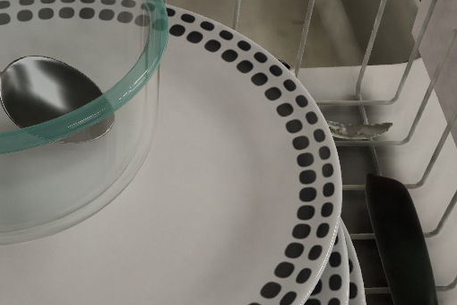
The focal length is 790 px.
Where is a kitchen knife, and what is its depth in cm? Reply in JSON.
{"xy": [400, 257], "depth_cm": 42.1}
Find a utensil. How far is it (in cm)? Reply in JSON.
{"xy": [340, 131], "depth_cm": 48.5}
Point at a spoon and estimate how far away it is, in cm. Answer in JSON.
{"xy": [22, 99], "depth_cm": 37.0}
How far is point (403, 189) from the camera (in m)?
0.45
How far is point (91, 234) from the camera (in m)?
0.34
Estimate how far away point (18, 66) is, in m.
0.38
